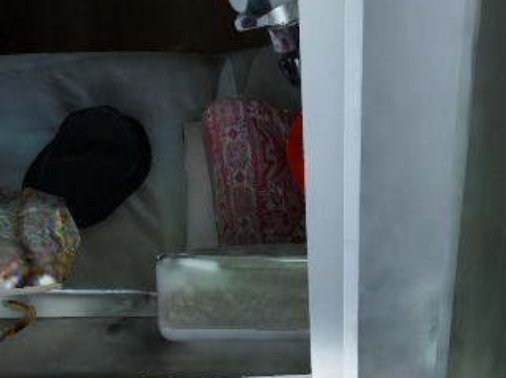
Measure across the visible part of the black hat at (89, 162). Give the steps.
True size ≈ 18.5 cm
Endpoints: (55, 136), (131, 193)
Apparent size = √((131 - 55)² + (193 - 136)²) = 95 px
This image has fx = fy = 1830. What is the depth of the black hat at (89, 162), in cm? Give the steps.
Depth = focal length · true size / apparent size = 1830 · 18.5 / 95 = 356.4 cm
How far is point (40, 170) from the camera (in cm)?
337.8
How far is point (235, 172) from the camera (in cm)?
326.1
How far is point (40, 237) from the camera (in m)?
2.916
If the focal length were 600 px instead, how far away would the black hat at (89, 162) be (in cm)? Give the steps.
Depth = focal length · true size / apparent size = 600 · 18.5 / 95 = 116.8 cm
